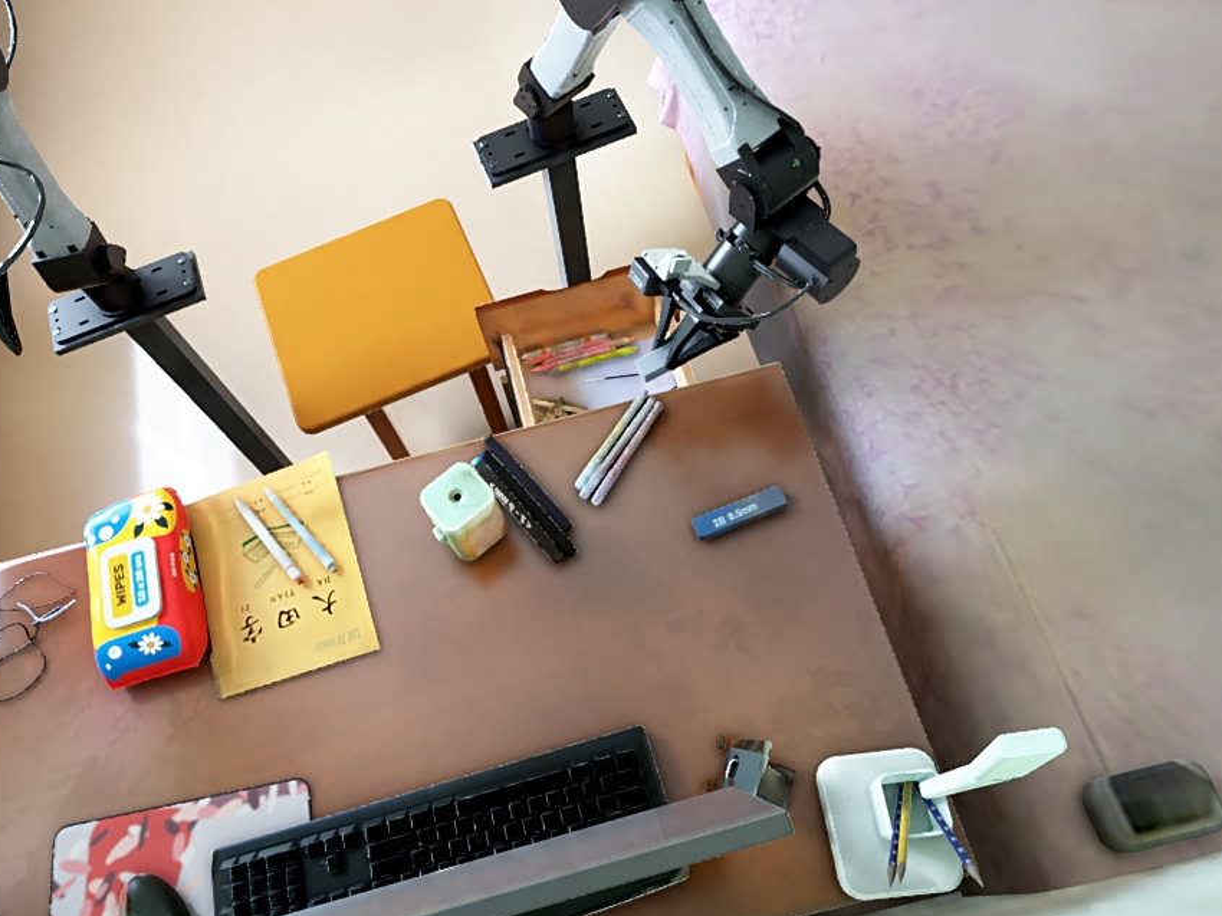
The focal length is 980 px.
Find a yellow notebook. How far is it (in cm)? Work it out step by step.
Pixel: (266, 616)
Opposite edges: (202, 593), (354, 553)
Span in pixels = √((354 - 202)² + (593 - 553)²) = 157 px
Physical span ≈ 18.4 cm
Depth = focal length × physical span / span in pixels = 980 × 18.4 / 157 = 114.9 cm
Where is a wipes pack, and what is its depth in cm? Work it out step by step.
Pixel: (134, 545)
Opposite edges: (125, 499), (158, 677)
Span in pixels = √((158 - 125)² + (677 - 499)²) = 181 px
Physical span ≈ 21.0 cm
Depth = focal length × physical span / span in pixels = 980 × 21.0 / 181 = 113.7 cm
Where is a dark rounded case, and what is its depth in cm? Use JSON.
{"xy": [1189, 801], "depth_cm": 108.9}
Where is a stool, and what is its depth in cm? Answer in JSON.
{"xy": [364, 305], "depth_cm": 167.9}
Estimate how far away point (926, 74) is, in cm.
163.8
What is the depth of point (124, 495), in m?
2.09
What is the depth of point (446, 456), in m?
1.17
